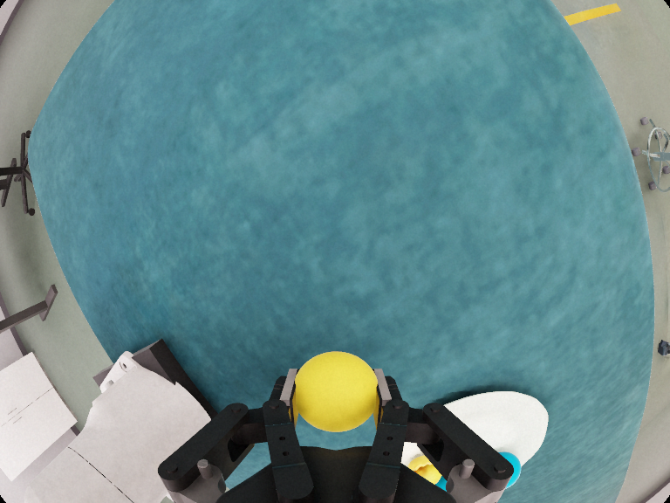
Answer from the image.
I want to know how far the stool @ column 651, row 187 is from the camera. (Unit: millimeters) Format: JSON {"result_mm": 669}
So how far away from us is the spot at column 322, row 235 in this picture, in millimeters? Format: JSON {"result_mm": 222}
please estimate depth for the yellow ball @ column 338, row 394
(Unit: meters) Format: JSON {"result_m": 0.131}
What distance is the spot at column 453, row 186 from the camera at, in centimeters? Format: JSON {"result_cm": 19.9}
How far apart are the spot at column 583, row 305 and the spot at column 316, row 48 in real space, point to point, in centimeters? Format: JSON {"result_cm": 33.4}
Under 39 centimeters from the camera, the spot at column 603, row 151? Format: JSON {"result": true}
